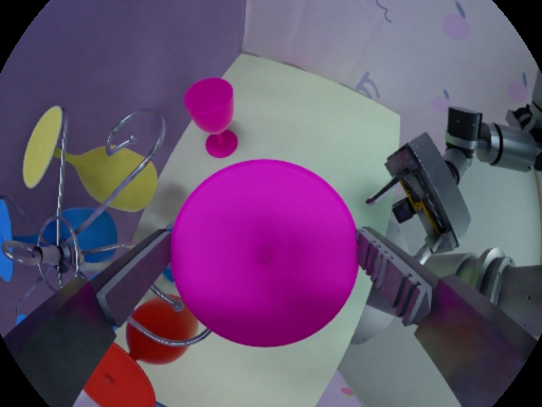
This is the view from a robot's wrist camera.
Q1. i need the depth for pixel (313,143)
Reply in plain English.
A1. It's about 46.9 cm away.

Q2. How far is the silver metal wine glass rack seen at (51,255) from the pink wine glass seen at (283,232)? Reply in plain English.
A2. That's roughly 14.9 cm.

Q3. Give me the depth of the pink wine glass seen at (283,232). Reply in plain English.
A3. Approximately 7.8 cm.

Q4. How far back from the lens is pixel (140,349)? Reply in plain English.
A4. About 12.5 cm from the camera.

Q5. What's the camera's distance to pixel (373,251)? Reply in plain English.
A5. Its depth is about 6.1 cm.

